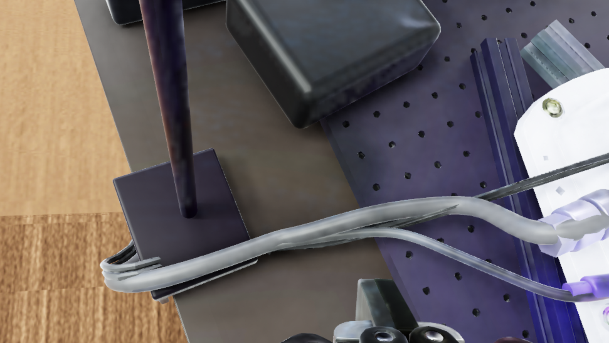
Prompt: how much further forward from the gripper tips to point [368, 188]
(Unit: mm)
Response: 169 millimetres.

Prompt: how much further forward from the gripper tips to point [527, 304]
(Unit: mm)
Response: 140 millimetres.

Prompt: how much further forward from the gripper tips to point [241, 117]
(Unit: mm)
Response: 198 millimetres.

Prompt: Compute the lateral displacement of point [527, 304] from the center of the fingertips. (Unit: mm)
Response: 131 millimetres to the right.

Prompt: In the gripper's own coordinates, how far up or down is point [527, 304] from its approach axis? (Unit: mm)
Response: 70 millimetres down.

Prompt: Relative to the hand, does point [241, 117] fall on the left or right?
Response: Left.

Prompt: To point directly at point [241, 117], which way does the arm need to shift in the wrist camera view, upward or downward?
Response: Up.

